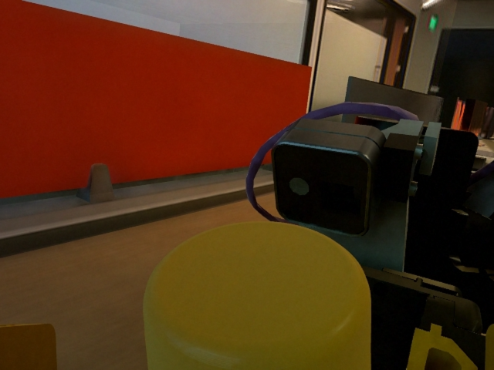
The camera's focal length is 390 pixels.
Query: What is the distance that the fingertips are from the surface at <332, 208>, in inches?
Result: 3.6 in
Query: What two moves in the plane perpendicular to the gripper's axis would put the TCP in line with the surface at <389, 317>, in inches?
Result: Right: 2.2 in; down: 1.1 in
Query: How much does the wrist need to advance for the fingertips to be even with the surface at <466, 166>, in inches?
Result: 6.2 in
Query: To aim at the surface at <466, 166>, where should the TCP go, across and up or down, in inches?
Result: Right: 5.1 in; up: 1.4 in
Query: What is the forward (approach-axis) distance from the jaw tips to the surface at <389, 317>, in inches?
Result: 3.1 in
